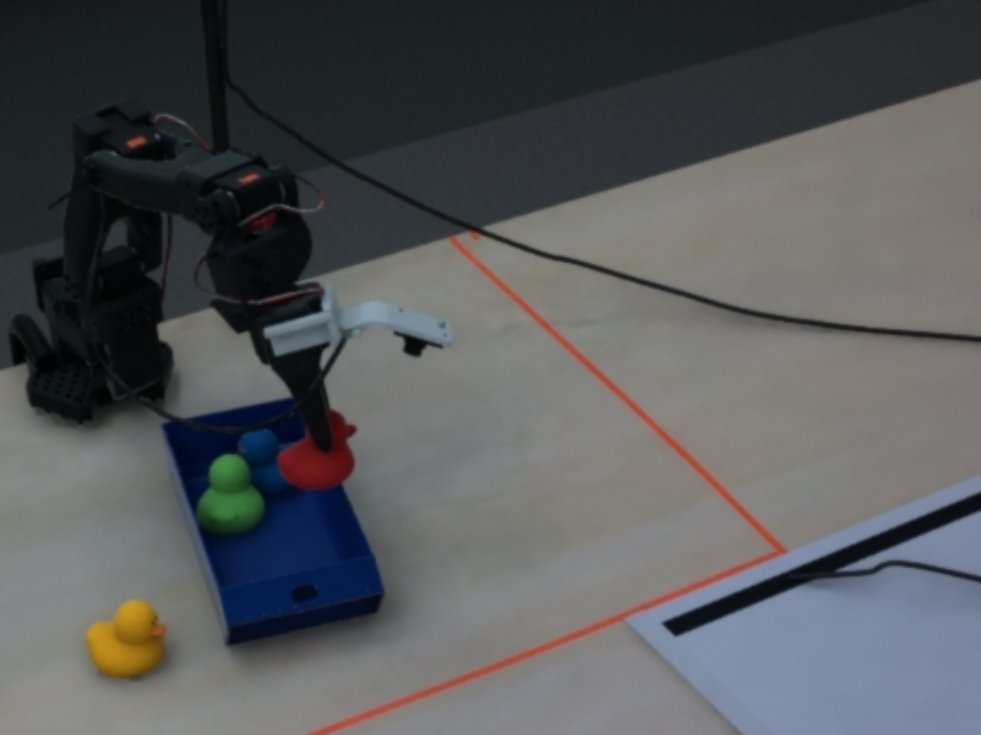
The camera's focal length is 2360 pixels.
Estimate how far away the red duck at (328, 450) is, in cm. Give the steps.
True size ≈ 5.4 cm
Opposite edges: (294, 484), (354, 425)
Apparent size = √((354 - 294)² + (484 - 425)²) = 84 px
Depth = focal length × true size / apparent size = 2360 × 5.4 / 84 = 151.7 cm
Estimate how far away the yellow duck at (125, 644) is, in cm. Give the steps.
True size ≈ 4.9 cm
Opposite edges: (95, 666), (158, 622)
Apparent size = √((158 - 95)² + (666 - 622)²) = 77 px
Depth = focal length × true size / apparent size = 2360 × 4.9 / 77 = 150.2 cm
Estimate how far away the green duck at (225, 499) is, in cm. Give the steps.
True size ≈ 4.9 cm
Opposite edges: (211, 467), (241, 533)
Apparent size = √((241 - 211)² + (533 - 467)²) = 72 px
Depth = focal length × true size / apparent size = 2360 × 4.9 / 72 = 160.6 cm
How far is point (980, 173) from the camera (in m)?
1.94
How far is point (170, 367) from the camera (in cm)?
173.0
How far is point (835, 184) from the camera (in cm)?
194.1
